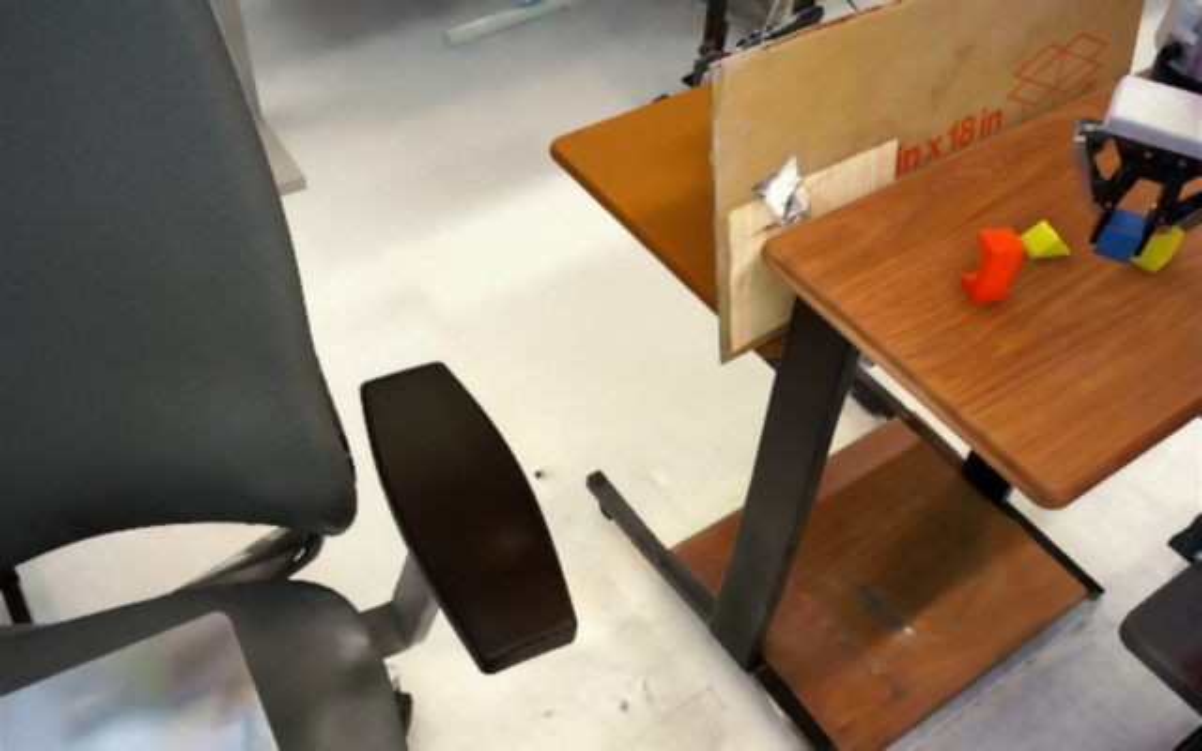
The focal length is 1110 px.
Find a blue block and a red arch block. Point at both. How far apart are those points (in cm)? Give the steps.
Blue block: at (1129, 224), depth ≈ 91.6 cm
Red arch block: at (1003, 250), depth ≈ 93.0 cm
Gap across the image ≈ 10.0 cm
Depth gap = 93.0 − 91.6 = 1.4 cm
Total distance = √(gap across the image² + depth gap²) = √(10.0² + 1.4²) = 10.1 cm
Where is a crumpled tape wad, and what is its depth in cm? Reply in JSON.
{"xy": [787, 209], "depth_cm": 102.9}
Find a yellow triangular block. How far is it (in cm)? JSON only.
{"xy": [1045, 241], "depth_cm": 101.5}
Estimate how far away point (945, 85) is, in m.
1.098
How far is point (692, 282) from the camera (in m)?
1.181
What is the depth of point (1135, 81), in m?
0.761
